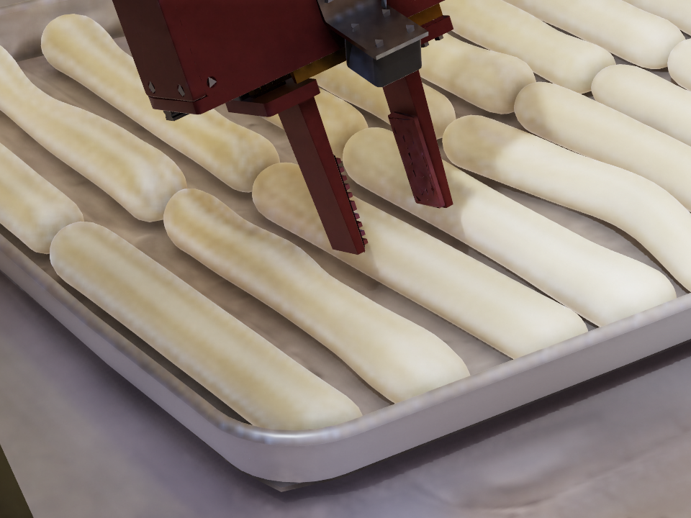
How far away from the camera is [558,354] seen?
81.6 cm

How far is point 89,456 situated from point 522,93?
35.2 cm

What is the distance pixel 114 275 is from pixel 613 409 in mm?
220

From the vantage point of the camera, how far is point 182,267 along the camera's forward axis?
941 mm

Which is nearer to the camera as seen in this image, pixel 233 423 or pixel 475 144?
pixel 233 423

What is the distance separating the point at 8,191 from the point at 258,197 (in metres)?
0.116

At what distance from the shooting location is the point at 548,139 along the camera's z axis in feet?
3.464

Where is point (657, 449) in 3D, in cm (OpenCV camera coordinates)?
(12.3, 7.5, 81.5)

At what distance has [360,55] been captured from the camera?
0.853 metres

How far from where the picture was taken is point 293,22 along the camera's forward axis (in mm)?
852

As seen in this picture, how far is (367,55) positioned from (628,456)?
193 mm

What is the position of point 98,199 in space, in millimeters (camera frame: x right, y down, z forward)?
(-119, -29, 1003)

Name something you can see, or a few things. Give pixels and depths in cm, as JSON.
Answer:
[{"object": "pale yellow dough stick", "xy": [661, 224], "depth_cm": 92.3}]

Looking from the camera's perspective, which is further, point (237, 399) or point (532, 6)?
point (532, 6)

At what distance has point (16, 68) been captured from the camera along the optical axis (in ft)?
3.589

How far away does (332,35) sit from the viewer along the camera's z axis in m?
0.862

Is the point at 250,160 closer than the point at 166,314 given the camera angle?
No

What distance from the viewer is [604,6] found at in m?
1.156
